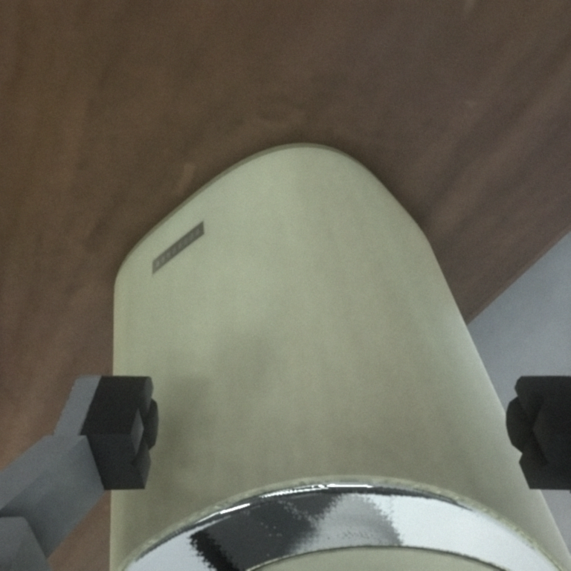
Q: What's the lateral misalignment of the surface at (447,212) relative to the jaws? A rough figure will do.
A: Right: 6 cm.
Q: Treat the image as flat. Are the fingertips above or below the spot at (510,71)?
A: Below.
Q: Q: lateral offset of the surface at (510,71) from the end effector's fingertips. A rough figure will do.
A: Right: 7 cm.
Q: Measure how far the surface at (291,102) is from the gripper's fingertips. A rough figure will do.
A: ~11 cm.
